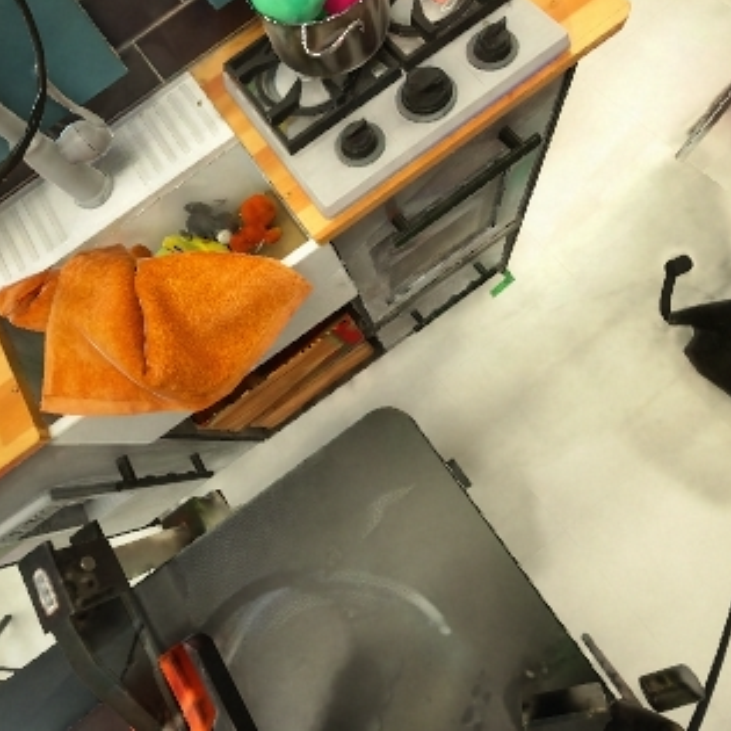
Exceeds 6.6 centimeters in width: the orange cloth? Yes.
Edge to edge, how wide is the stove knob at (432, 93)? Roughly 5 centimeters.
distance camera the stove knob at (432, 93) Roughly 36 centimeters.
